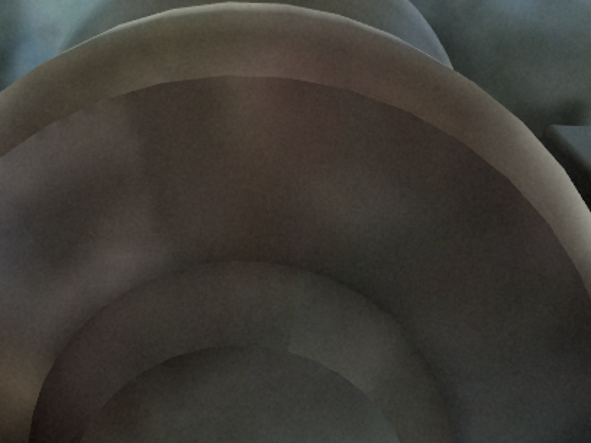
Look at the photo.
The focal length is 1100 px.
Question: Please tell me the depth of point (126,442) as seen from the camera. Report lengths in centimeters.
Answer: 4.8

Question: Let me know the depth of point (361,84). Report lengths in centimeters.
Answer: 5.2

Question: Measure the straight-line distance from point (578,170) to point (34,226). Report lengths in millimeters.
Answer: 46

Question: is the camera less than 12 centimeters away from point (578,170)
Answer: yes

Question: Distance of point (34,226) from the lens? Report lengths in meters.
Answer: 0.051

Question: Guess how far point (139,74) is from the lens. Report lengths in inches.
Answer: 2.0

